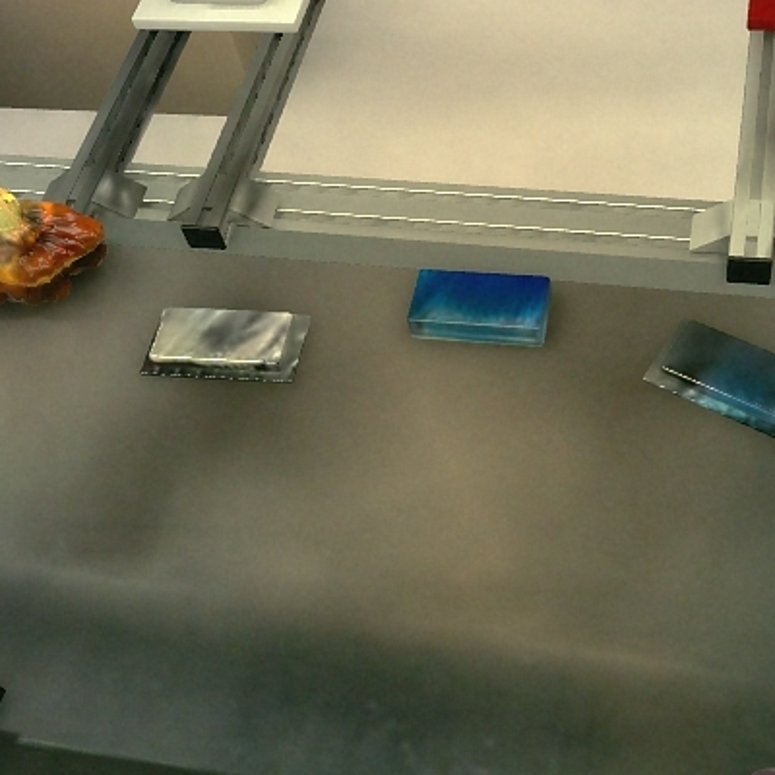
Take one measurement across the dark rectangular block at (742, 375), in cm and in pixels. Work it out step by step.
Physical span ≈ 5.4 cm
Endpoints: (725, 416), (756, 345)
Span in pixels = √((756 − 725)² + (416 − 345)²) = 77 px
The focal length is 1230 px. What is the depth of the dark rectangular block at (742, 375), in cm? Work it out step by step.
Depth = focal length × physical span / span in pixels = 1230 × 5.4 / 77 = 86.3 cm
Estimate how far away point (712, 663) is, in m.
0.720
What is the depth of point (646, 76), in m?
2.111
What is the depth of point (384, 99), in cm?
216.0
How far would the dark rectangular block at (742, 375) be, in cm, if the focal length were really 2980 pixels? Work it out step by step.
Depth = focal length × physical span / span in pixels = 2980 × 5.4 / 77 = 209.0 cm
